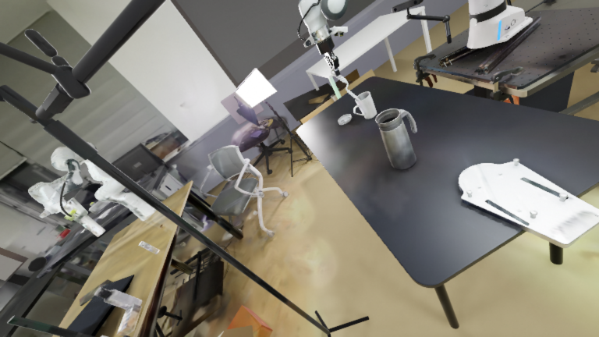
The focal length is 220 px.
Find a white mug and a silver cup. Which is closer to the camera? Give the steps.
White mug: at (367, 112), depth ≈ 118.9 cm
Silver cup: at (391, 134), depth ≈ 75.1 cm
Depths: 75.1 < 118.9
Answer: silver cup
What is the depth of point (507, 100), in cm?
88.1
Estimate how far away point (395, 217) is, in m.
0.73
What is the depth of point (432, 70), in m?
1.17
